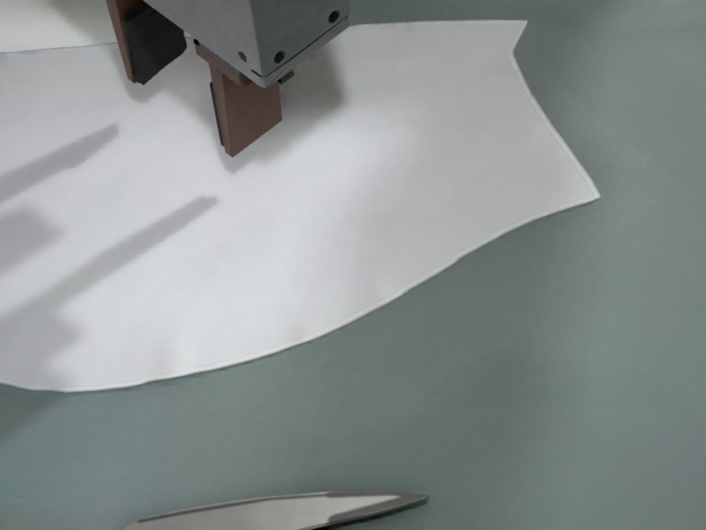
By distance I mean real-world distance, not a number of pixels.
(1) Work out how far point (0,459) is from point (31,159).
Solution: 152 mm.
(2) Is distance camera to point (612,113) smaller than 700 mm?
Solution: No.
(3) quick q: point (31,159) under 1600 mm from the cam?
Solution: Yes.
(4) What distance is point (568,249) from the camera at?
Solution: 1006 mm.
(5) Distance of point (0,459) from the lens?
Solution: 948 mm.
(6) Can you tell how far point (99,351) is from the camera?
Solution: 979 mm.
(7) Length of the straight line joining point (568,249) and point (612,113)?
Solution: 77 mm.
